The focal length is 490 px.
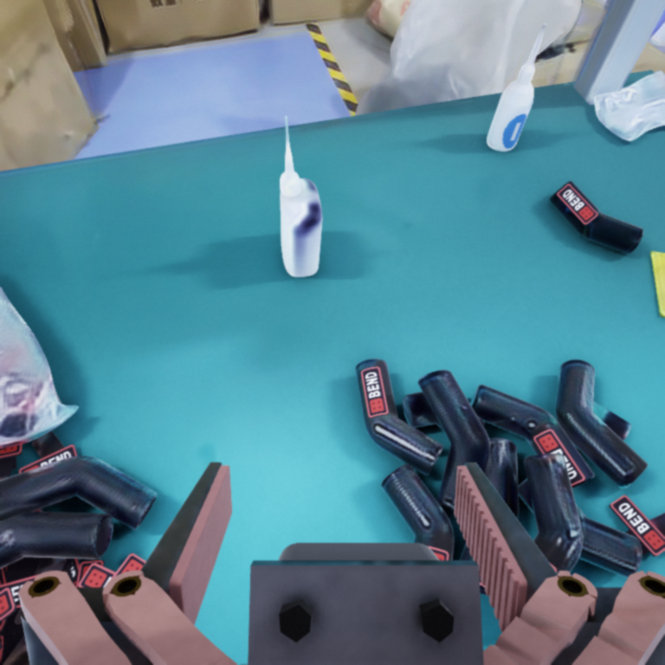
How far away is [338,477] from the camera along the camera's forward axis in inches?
12.26

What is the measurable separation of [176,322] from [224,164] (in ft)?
0.584

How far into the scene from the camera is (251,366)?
351mm

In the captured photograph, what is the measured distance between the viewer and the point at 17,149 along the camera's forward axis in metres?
1.361

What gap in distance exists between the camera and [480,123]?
50.0 cm

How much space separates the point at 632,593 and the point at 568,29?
4.692ft

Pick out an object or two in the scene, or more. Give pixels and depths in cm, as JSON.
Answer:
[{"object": "crumpled clear plastic bag", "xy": [623, 116], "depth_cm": 49.5}, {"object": "label", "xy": [640, 526], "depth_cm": 29.4}, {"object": "white glue bottle", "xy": [296, 251], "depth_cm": 36.6}]

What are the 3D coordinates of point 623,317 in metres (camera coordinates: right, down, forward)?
(0.227, -0.012, 0.378)

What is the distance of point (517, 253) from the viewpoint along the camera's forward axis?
0.410 meters

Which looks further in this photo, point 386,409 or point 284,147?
point 284,147

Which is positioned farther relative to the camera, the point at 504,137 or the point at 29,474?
the point at 504,137

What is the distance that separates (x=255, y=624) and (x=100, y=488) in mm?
268

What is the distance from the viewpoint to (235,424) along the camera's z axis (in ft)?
1.078

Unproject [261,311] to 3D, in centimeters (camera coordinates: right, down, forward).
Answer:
(-5.5, -1.6, 37.6)

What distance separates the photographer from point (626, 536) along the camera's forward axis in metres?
0.276

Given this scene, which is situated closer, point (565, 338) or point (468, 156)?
point (565, 338)

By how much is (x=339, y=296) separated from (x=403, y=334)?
0.193 ft

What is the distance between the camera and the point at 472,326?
0.372 meters
